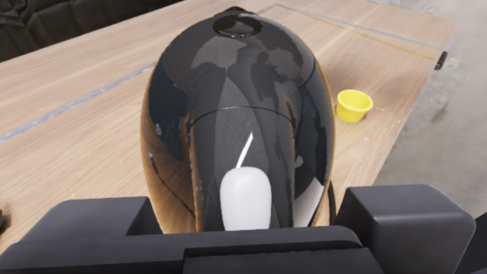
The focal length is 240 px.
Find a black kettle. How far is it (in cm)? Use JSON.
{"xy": [203, 153], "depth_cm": 8.6}
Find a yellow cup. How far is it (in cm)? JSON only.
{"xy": [349, 112], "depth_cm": 38.0}
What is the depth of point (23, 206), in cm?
29.4
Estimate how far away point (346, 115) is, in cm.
38.8
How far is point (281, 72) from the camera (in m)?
0.111
